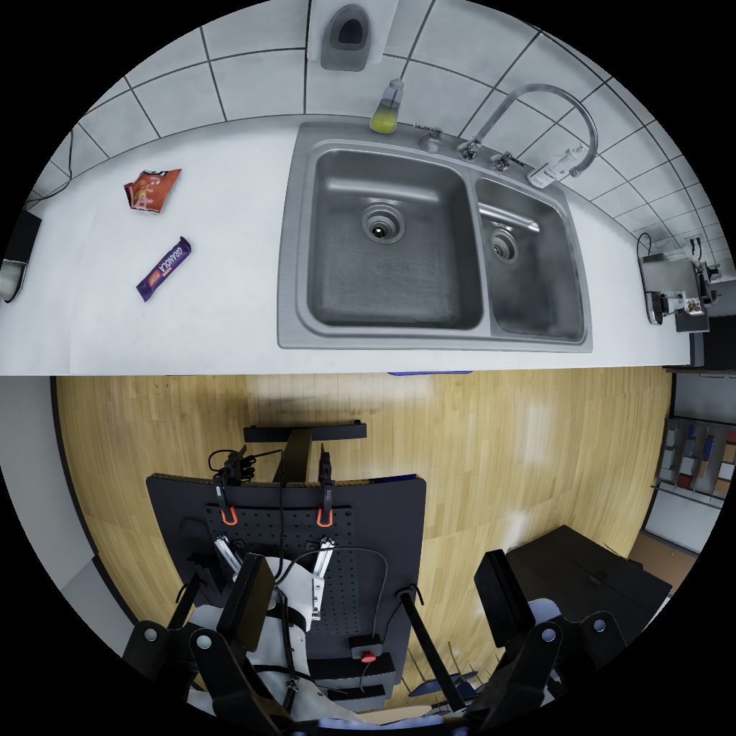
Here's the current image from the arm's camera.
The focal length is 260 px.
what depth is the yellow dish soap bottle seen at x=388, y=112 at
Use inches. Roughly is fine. Roughly 15 inches.
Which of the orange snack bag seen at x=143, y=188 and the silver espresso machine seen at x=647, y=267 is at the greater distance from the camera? The silver espresso machine.
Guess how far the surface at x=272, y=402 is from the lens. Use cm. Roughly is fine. Roughly 124 centimeters.
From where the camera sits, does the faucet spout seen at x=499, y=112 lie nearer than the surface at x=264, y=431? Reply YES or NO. YES.
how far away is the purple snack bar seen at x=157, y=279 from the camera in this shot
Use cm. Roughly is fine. Roughly 36 centimeters.
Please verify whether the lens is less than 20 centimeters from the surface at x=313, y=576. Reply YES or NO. NO.
